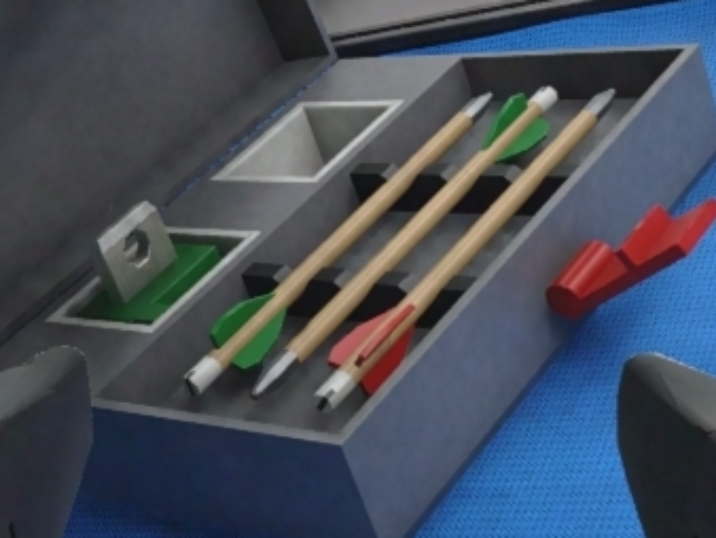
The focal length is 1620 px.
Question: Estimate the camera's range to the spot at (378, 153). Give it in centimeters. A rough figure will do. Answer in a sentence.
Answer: The camera is 61 centimeters from the spot at (378, 153).

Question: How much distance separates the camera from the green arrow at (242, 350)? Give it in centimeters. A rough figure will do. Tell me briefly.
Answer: 52 centimeters, roughly.

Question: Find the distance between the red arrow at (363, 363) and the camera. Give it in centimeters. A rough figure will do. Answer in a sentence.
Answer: The camera is 48 centimeters from the red arrow at (363, 363).

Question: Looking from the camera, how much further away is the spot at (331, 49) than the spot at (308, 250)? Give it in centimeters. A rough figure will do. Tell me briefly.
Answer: by 11 centimeters

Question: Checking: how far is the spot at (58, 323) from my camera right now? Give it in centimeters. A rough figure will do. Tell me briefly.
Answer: Roughly 56 centimeters from the viewpoint.

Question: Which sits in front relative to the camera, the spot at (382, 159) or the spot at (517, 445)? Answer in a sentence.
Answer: The spot at (517, 445) is nearer.

